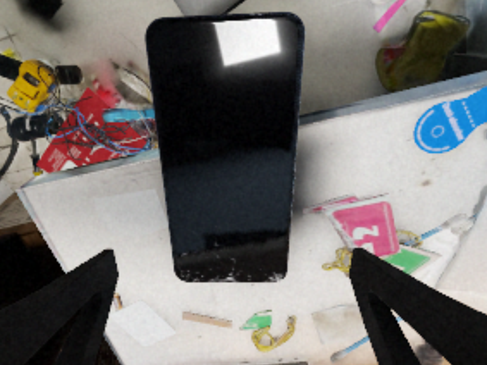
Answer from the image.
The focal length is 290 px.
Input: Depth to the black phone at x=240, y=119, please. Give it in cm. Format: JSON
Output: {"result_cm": 15.0}
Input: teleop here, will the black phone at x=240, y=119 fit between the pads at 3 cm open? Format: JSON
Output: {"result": false}
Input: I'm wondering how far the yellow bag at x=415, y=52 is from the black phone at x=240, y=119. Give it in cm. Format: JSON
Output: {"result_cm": 90.5}
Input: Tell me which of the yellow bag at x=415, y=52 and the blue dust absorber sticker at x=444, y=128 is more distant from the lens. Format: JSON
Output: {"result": "yellow bag"}
